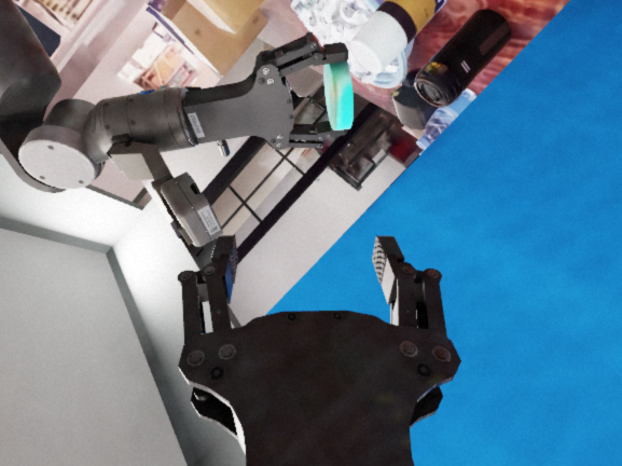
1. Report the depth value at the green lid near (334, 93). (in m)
~0.278 m.
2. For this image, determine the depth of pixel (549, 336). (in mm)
~330 mm.
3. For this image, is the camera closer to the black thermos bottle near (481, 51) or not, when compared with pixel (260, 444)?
No.
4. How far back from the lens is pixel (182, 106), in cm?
~28.2 cm.
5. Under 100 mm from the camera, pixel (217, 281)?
No.
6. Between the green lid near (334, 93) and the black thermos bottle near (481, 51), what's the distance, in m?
~0.441 m.
